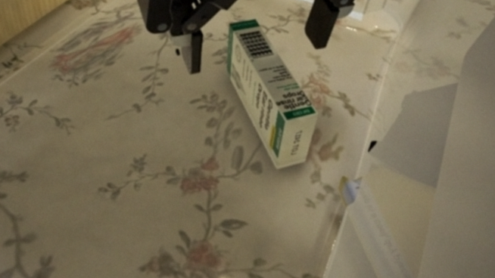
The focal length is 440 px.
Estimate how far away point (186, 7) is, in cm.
25.3
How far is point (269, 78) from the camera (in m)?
0.293
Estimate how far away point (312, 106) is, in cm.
27.5
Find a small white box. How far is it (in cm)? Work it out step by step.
Location: (257, 68)
Edges: (236, 22), (306, 157)
Size in pixels = √((306 − 236)² + (157 − 22)²) = 152 px
Real size ≈ 11.1 cm
Depth = focal length × real size / size in pixels = 440 × 11.1 / 152 = 32.1 cm
